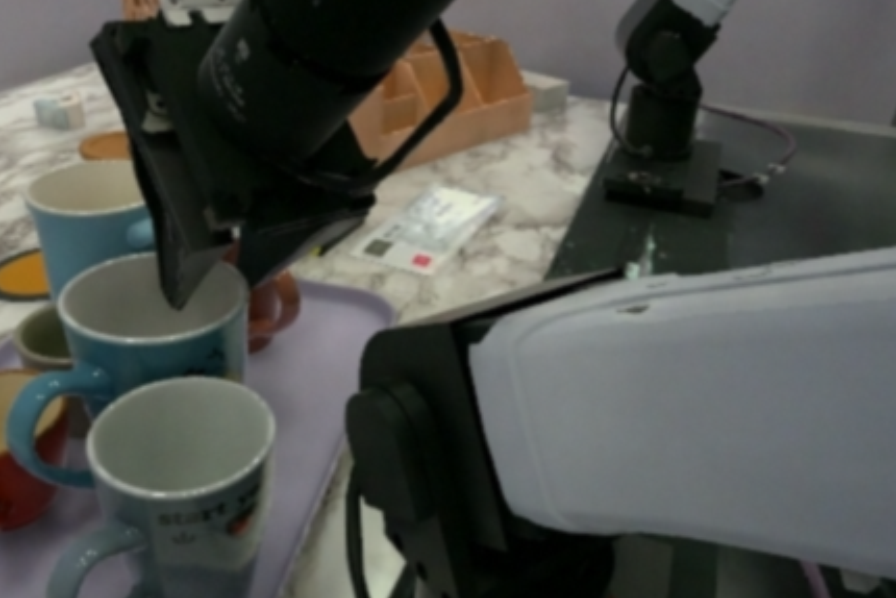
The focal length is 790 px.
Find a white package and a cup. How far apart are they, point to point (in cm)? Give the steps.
White package: at (411, 228), depth ≈ 65.7 cm
Cup: at (163, 484), depth ≈ 33.7 cm
Gap across the image ≈ 18.7 cm
Depth gap = 65.7 - 33.7 = 32.0 cm
Distance = √(gap across the image² + depth gap²) = √(18.7² + 32.0²) = 37.1 cm
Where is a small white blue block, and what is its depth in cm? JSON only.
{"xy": [57, 111], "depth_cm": 84.8}
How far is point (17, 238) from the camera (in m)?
0.635
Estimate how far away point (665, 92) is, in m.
0.718
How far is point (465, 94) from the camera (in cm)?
85.7
